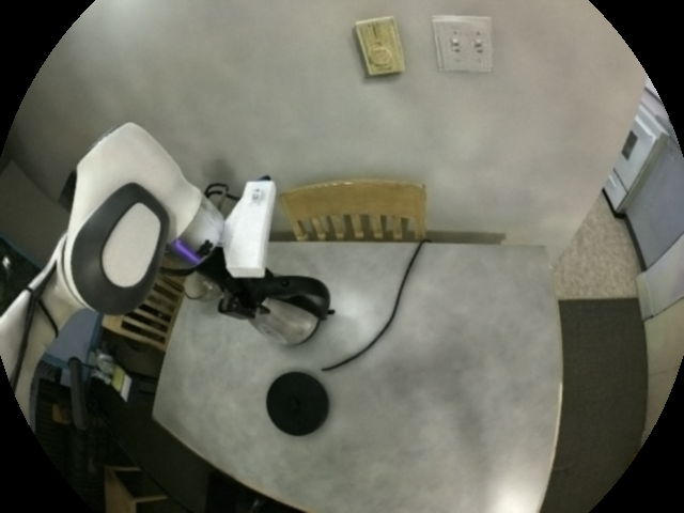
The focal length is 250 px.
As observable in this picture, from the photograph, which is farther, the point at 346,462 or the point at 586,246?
the point at 586,246

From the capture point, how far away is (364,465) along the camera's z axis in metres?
0.395

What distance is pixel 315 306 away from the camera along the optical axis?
56.2 centimetres

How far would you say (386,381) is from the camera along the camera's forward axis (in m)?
0.487

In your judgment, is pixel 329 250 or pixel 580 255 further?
pixel 580 255

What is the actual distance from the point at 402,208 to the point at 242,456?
79.7cm

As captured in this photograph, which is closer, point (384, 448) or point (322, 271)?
point (384, 448)

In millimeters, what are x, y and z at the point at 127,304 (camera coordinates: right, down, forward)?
(-174, 39, 143)

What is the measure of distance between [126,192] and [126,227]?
30mm

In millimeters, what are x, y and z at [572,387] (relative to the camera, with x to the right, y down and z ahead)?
(1235, 702, 758)

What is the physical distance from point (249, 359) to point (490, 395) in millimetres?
607

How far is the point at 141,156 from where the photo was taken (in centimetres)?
15.5

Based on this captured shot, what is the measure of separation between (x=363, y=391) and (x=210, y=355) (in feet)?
1.585

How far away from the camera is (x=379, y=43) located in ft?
1.049

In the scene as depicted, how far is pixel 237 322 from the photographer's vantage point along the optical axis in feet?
2.216

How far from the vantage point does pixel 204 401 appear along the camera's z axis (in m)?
0.565

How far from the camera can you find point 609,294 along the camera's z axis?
34.47 inches

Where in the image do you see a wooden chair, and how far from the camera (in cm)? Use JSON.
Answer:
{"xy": [340, 199], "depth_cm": 67.2}
